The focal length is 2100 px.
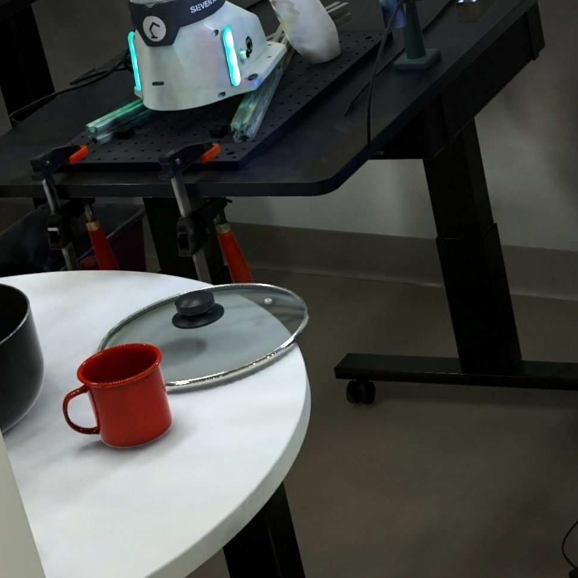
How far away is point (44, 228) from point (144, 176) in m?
1.278

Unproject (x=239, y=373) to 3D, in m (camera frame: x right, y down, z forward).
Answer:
(-0.054, 0.092, 2.292)

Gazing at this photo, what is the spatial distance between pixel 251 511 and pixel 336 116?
2.550 ft

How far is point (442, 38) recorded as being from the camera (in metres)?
2.895

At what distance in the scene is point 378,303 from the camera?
411.4 centimetres

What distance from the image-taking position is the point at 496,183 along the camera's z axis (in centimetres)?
393.6

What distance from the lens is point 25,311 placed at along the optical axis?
2.368m

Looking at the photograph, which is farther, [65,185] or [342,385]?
[342,385]

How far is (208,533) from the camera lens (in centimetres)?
200.5

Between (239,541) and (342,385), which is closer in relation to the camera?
(239,541)

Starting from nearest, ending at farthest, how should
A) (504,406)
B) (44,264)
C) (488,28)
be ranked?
(488,28) → (504,406) → (44,264)

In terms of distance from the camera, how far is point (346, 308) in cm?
412.5

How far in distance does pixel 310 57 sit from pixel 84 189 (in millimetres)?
393

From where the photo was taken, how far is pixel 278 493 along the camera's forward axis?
2897 mm

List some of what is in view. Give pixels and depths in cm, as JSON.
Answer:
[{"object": "glass pot lid", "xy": [239, 342], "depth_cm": 232.0}, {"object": "red mug", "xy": [123, 378], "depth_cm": 224.4}]

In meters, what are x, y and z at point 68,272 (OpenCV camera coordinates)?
(-0.281, -0.021, 2.667)

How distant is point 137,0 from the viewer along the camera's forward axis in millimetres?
2667

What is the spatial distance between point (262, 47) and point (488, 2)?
538mm
